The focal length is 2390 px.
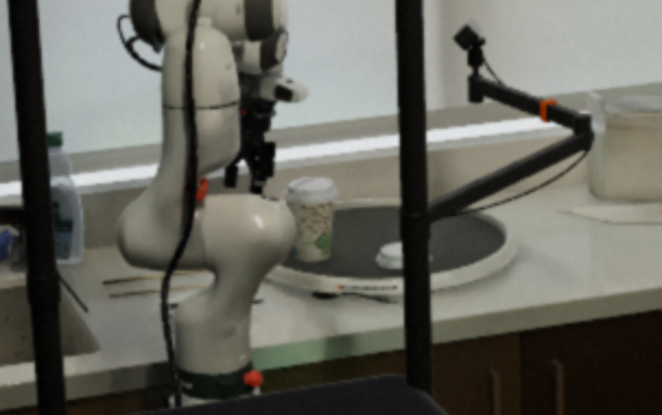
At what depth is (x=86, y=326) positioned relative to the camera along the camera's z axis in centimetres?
382.6

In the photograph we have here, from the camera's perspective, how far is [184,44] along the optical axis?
10.935 feet

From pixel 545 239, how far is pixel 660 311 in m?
0.32

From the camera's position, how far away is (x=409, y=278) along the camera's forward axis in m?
3.28

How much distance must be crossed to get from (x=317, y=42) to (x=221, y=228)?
100.5cm

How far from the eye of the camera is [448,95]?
14.559ft

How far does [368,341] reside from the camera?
12.323 ft

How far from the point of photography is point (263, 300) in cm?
385.7

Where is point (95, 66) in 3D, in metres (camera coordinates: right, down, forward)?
(-0.415, -0.248, 4.211)

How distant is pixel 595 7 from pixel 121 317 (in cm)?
118.2

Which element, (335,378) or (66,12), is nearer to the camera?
(335,378)

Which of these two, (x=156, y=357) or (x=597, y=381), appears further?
(x=597, y=381)

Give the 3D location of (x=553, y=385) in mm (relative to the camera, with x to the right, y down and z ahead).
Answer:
(364, 291, 3894)

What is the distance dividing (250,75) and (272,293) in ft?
1.19

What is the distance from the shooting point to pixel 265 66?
12.490ft

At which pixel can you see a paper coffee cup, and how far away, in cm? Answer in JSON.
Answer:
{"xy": [311, 219], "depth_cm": 398.5}

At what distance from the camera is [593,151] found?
435.7 cm

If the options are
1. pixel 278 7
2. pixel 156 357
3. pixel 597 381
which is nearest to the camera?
pixel 278 7
